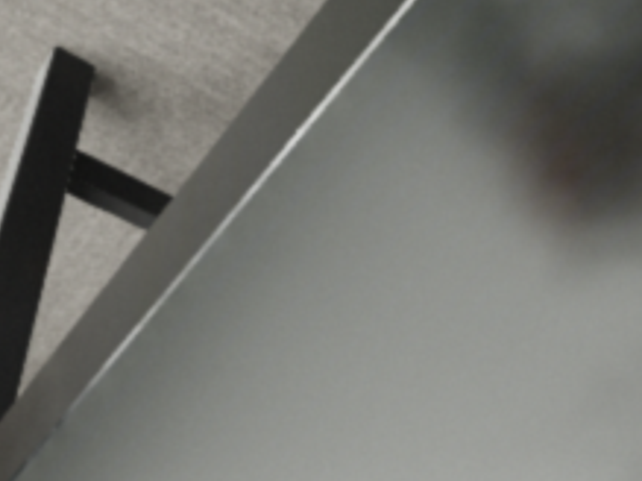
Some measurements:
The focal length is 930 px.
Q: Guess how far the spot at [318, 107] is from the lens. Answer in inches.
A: 4.8 inches.
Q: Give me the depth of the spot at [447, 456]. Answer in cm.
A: 17.2 centimeters.
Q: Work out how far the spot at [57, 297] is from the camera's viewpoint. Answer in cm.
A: 114.6 centimeters.
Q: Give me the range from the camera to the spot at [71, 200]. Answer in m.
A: 1.054 meters.
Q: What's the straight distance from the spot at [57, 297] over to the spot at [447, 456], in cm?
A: 102.7 centimeters.
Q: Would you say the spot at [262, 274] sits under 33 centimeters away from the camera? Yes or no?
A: Yes.
